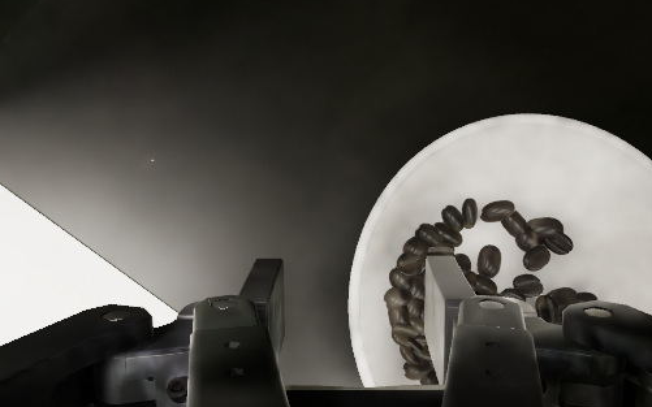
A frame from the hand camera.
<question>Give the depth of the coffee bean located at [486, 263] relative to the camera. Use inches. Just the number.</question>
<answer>8.6</answer>
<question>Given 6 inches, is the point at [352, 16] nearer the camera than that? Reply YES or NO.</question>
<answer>NO</answer>
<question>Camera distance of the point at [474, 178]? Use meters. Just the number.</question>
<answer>0.219</answer>
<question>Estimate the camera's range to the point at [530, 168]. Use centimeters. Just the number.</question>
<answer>21.4</answer>
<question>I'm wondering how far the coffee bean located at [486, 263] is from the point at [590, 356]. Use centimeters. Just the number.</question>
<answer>11.4</answer>
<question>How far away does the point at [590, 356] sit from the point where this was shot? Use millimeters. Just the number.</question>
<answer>105</answer>
